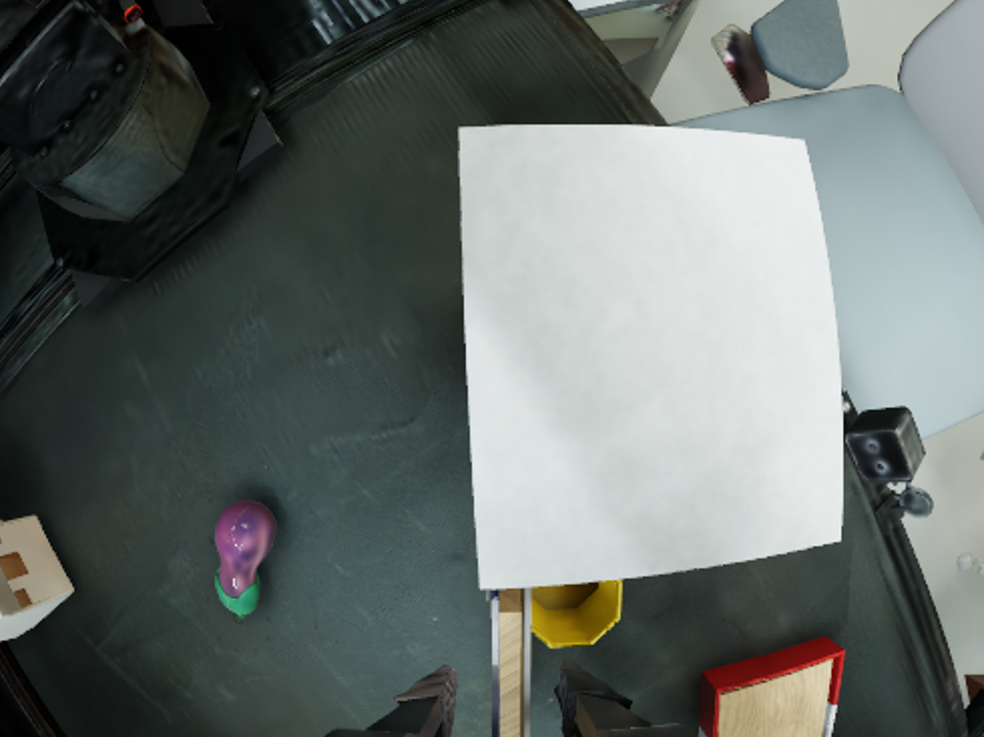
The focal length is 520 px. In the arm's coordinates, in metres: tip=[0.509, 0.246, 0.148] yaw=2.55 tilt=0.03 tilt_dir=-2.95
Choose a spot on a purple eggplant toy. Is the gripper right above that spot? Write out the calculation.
Purple eggplant toy: at (233, 541)
Where the gripper would land: (503, 580)
Error right in the picture ≈ -0.158 m
Error up in the picture ≈ 0.013 m
Picture right, in the arm's axes = (cos(yaw), sin(yaw)) = (cos(2.55), sin(2.55)) = (-0.830, 0.558)
Picture up, in the arm's axes = (-sin(yaw), cos(yaw)) = (-0.558, -0.830)
Move = error right × picture right + error up × picture up = -0.158 × (-0.830, 0.558) + 0.013 × (-0.558, -0.830) = (0.124, -0.099) m
Target = tip + move = (0.509, 0.246) + (0.124, -0.099) = (0.633, 0.147) m
Distance to move = √(0.124² + (-0.099)²) = 0.159 m
Lined up (within 0.02 m)? 0.159 ≥ 0.02, so no
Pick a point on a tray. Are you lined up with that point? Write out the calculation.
Tray: at (792, 661)
Where the gripper would land: (503, 580)
Error right in the picture ≈ 0.199 m
Error up in the picture ≈ -0.086 m
Picture right, in the arm's axes = (cos(yaw), sin(yaw)) = (cos(2.55), sin(2.55)) = (-0.830, 0.558)
Picture up, in the arm's axes = (-sin(yaw), cos(yaw)) = (-0.558, -0.830)
Move = error right × picture right + error up × picture up = 0.199 × (-0.830, 0.558) + (-0.086) × (-0.558, -0.830) = (-0.117, 0.182) m
Target = tip + move = (0.509, 0.246) + (-0.117, 0.182) = (0.392, 0.428) m
Distance to move = √((-0.117)² + 0.182²) = 0.216 m
Lined up (within 0.02 m)? 0.216 ≥ 0.02, so no
